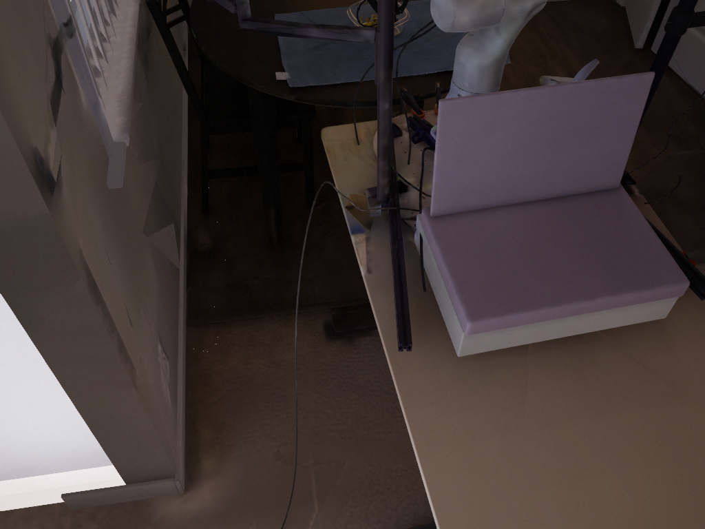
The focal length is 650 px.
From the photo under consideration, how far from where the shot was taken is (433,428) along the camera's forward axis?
1.125m

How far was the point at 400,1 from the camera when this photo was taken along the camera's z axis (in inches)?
83.92

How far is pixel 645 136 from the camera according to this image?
9.523 feet

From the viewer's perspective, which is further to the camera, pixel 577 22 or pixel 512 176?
pixel 577 22

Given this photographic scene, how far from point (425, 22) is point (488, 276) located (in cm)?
117.0

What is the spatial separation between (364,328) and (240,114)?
2.758ft

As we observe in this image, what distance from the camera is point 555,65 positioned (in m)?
3.250

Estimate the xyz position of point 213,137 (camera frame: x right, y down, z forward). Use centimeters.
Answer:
(-60.4, -55.3, 282.7)

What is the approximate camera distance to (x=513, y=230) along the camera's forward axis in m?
1.243

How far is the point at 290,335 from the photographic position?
2173 millimetres

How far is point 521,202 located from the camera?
1.291 metres

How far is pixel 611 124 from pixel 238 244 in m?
1.533

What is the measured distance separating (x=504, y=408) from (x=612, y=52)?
109.61 inches

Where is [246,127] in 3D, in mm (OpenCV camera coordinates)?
(-367, -477, 2254)

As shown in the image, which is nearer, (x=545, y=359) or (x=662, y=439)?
(x=662, y=439)

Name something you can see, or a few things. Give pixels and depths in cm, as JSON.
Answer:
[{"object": "black chair", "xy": [217, 107], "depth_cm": 224.7}, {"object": "open hinged box", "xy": [516, 251], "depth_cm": 120.9}]

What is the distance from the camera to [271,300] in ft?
7.431

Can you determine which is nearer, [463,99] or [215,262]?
[463,99]
